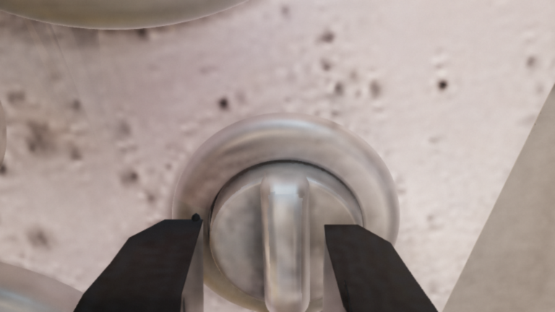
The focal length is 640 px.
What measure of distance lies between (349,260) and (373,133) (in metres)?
0.040

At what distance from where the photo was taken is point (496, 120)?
0.145m

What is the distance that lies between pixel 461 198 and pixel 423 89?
30 millimetres

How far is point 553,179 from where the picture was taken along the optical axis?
2.697 ft

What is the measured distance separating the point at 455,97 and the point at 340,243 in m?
0.046

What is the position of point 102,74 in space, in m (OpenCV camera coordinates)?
(-0.039, -0.018, 0.142)

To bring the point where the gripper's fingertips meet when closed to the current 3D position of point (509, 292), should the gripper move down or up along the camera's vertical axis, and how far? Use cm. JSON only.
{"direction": "down", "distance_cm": 16.8}

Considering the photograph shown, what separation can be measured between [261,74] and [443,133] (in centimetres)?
4.3

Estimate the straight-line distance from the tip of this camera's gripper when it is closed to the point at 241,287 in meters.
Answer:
0.020

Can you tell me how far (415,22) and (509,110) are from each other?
3.0 cm

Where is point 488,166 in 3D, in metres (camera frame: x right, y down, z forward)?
(0.049, 0.002, 0.150)

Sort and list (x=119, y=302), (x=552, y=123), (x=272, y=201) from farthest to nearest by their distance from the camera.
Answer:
(x=552, y=123)
(x=272, y=201)
(x=119, y=302)

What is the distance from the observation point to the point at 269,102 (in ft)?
0.473

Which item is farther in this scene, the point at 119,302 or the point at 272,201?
the point at 272,201

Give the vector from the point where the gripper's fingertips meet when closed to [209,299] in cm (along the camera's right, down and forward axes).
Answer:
(-1.5, 1.4, 3.3)

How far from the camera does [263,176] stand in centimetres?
14.1

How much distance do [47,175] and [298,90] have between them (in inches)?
2.50

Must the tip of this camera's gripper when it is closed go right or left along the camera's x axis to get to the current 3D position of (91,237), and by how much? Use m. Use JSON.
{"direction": "left", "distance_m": 0.043}

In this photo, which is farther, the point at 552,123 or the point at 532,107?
the point at 552,123

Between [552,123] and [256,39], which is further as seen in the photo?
[552,123]

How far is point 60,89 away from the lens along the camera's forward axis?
144 mm

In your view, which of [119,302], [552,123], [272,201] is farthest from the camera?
[552,123]

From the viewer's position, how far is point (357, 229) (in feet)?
0.410

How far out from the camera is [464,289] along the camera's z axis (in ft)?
2.947

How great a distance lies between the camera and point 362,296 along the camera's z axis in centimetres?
10.5

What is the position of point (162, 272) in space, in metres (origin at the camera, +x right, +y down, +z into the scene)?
(-0.020, 0.020, 0.111)

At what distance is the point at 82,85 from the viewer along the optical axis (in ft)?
0.471
